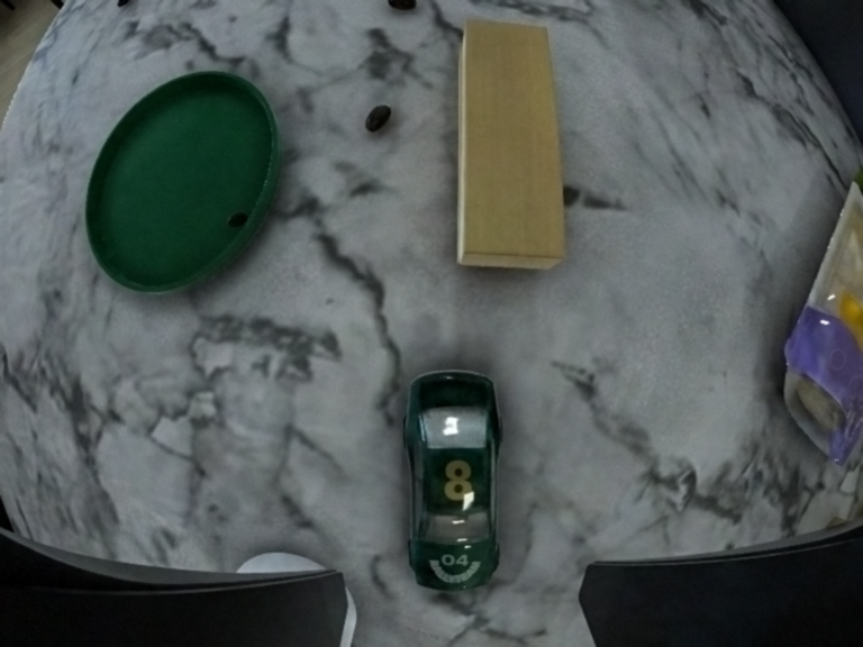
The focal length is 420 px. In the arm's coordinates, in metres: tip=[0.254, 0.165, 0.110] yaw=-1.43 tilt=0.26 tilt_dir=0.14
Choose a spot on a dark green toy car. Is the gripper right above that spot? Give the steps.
Dark green toy car: at (444, 442)
Going straight down, the gripper lands at: (458, 530)
Gap right in the image ≈ -0.004 m
Gap up in the image ≈ 0.027 m
Image right, in the arm's axes = (cos(yaw), sin(yaw)) = (cos(-1.43), sin(-1.43)) = (0.140, -0.990)
Image up, in the arm's axes = (-sin(yaw), cos(yaw)) = (0.990, 0.140)
Move = gap right × image right + gap up × image up = -0.004 × (0.140, -0.990) + 0.027 × (0.990, 0.140) = (0.026, 0.008) m
Target = tip + move = (0.254, 0.165) + (0.026, 0.008) = (0.280, 0.173) m
Distance to move = √(0.026² + 0.008²) = 0.027 m
Lined up (within 0.02 m)? 0.027 ≥ 0.02, so no
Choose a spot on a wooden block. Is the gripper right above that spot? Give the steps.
Wooden block: at (501, 82)
Going straight down, the gripper lands at: (458, 530)
Gap right in the image ≈ 0.012 m
Gap up in the image ≈ 0.122 m
Image right, in the arm's axes = (cos(yaw), sin(yaw)) = (cos(-1.43), sin(-1.43)) = (0.140, -0.990)
Image up, in the arm's axes = (-sin(yaw), cos(yaw)) = (0.990, 0.140)
Move = gap right × image right + gap up × image up = 0.012 × (0.140, -0.990) + 0.122 × (0.990, 0.140) = (0.122, 0.005) m
Target = tip + move = (0.254, 0.165) + (0.122, 0.005) = (0.376, 0.170) m
Distance to move = √(0.122² + 0.005²) = 0.122 m
Lined up (within 0.02 m)? 0.122 ≥ 0.02, so no
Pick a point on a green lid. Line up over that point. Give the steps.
Green lid: at (191, 138)
Going straight down, the gripper lands at: (458, 530)
Gap right in the image ≈ -0.096 m
Gap up in the image ≈ 0.127 m
Image right, in the arm's axes = (cos(yaw), sin(yaw)) = (cos(-1.43), sin(-1.43)) = (0.140, -0.990)
Image up, in the arm's axes = (-sin(yaw), cos(yaw)) = (0.990, 0.140)
Move = gap right × image right + gap up × image up = -0.096 × (0.140, -0.990) + 0.127 × (0.990, 0.140) = (0.112, 0.113) m
Target = tip + move = (0.254, 0.165) + (0.112, 0.113) = (0.366, 0.278) m
Distance to move = √(0.112² + 0.113²) = 0.159 m
Lined up before the move (within 0.02 m)? 0.159 ≥ 0.02, so no
